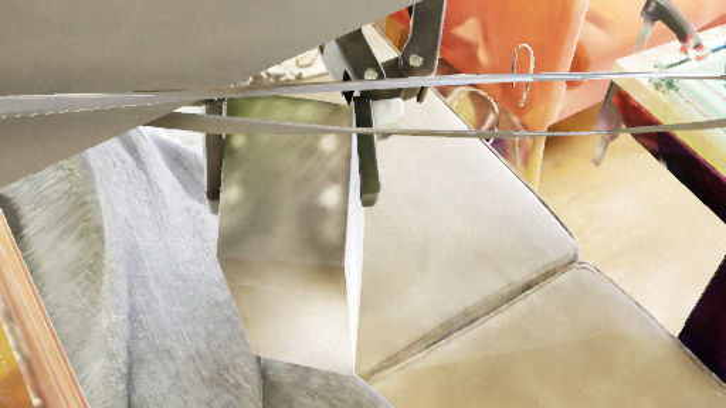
> Distance of point column 406, row 374 from the lens? Tell me briefly.
Maybe 1.07 m.
> how far is it point column 533, row 166 to point column 275, row 44
Tell me briefly.
Roughly 1.55 m.
> What's the range from the camera to point column 468, row 106? Tell me briefly.
1.63 m from the camera.
> Say which is nearer to the lens: point column 533, row 166 or point column 464, row 174. Answer in a sentence.
Point column 464, row 174 is closer to the camera.
> Give me the direct distance from point column 406, row 374 to point column 481, row 187. Answer in a sentence.
That's roughly 0.36 m.
> Of point column 121, row 244 and point column 275, row 44, which one is farther from the camera? Answer in a sentence.
Point column 121, row 244, it's more distant.
> Calculate the distance from point column 121, row 244 to point column 468, row 106. Tell me briefly.
roughly 0.99 m
